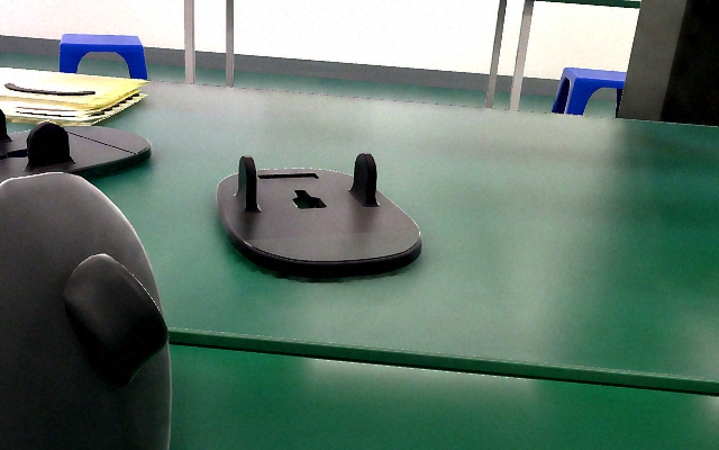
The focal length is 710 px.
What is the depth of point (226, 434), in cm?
19.6
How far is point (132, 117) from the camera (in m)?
0.508
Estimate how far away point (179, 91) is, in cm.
60.5
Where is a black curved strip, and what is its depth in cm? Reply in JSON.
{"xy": [9, 86], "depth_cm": 51.7}
